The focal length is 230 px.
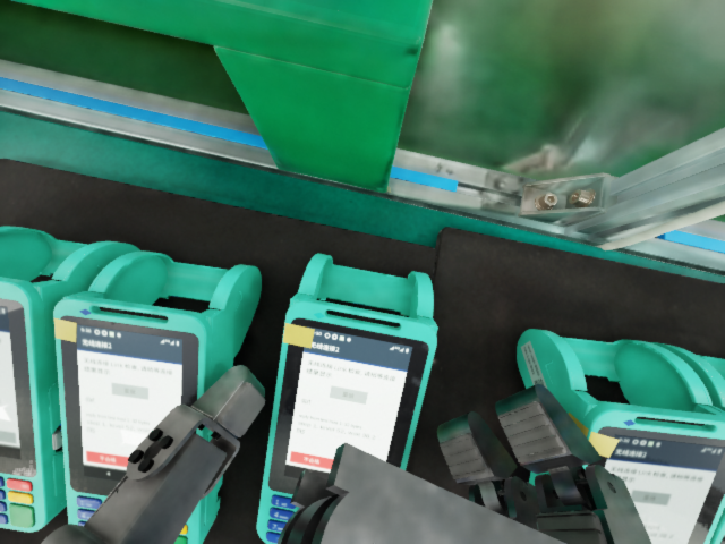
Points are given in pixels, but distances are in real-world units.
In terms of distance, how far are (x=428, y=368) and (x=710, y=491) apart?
0.485 ft

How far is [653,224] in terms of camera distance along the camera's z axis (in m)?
0.147

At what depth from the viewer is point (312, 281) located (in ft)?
0.424

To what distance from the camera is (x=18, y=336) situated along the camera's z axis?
0.380 ft

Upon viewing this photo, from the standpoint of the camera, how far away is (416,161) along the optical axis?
195 millimetres

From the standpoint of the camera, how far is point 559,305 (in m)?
0.172

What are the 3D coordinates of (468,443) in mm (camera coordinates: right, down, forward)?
(49, 79, 107)

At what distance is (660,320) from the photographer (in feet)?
0.564

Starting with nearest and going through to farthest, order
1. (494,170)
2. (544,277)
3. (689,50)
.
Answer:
(544,277) < (494,170) < (689,50)

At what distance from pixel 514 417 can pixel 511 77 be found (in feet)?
0.892

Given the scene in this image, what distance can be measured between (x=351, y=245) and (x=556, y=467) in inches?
6.06

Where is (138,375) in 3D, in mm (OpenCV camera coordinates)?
(-111, 52, 116)

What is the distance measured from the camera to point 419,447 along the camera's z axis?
0.523 feet

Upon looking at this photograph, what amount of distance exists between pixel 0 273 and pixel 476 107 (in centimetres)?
36.8

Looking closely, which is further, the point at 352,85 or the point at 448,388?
the point at 448,388

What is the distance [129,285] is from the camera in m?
0.145

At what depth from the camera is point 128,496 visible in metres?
0.079

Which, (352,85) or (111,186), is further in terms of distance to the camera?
(111,186)

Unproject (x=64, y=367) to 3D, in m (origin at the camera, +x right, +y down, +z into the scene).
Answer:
(-0.149, 0.048, 0.117)

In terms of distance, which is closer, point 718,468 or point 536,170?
point 718,468

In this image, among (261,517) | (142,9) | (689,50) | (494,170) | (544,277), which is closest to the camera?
(142,9)

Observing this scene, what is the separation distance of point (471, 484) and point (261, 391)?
11.3cm

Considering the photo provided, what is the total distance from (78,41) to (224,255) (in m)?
0.252
